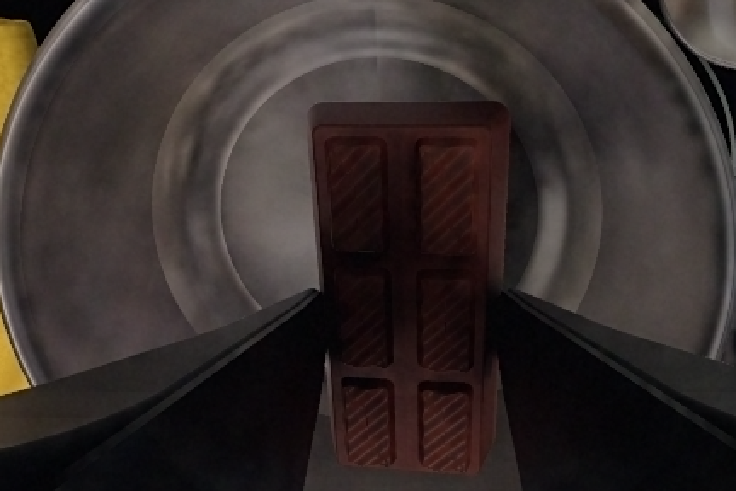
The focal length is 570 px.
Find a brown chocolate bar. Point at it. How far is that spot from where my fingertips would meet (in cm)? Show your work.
Where the fingertips would meet: at (406, 306), depth ≈ 10.5 cm
Brown chocolate bar: at (389, 331), depth ≈ 9.8 cm
Ahead = object depth - fingertip depth = 9.8 - 10.5 = -0.7 cm
Right of the fingertips ≈ -0.3 cm
Down from the fingertips ≈ 0.3 cm
Distance = sqrt(ahead^2 + right^2 + down^2) = sqrt((-0.7)^2 + (-0.3)^2 + 0.3^2) = 0.8 cm
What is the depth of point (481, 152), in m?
0.086
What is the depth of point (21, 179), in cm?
8.3
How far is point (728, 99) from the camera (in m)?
0.126
